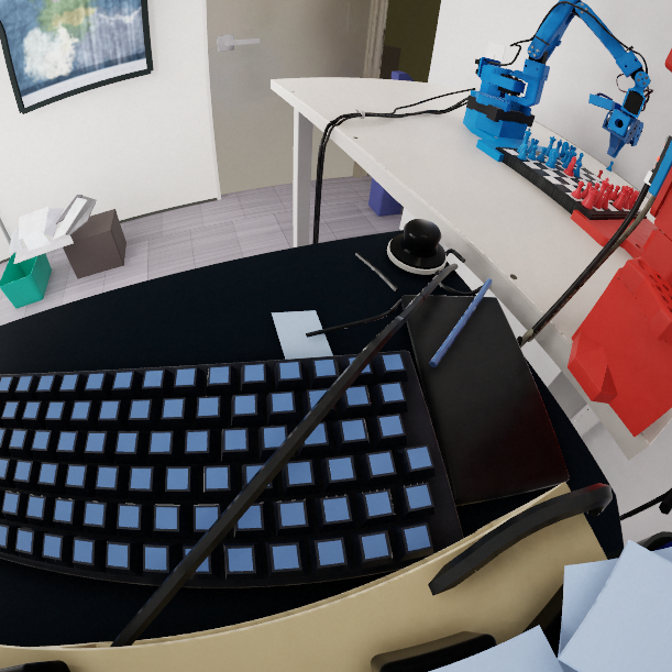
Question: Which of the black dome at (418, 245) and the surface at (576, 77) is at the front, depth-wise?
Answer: the black dome at (418, 245)

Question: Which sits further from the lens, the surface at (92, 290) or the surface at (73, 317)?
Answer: the surface at (92, 290)

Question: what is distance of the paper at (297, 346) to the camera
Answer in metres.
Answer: 0.229 metres

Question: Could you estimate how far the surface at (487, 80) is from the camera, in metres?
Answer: 0.497 metres

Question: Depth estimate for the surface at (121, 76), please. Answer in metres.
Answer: 1.042 metres

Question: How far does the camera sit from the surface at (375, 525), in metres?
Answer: 0.150 metres

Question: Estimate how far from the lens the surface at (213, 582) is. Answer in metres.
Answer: 0.127 metres

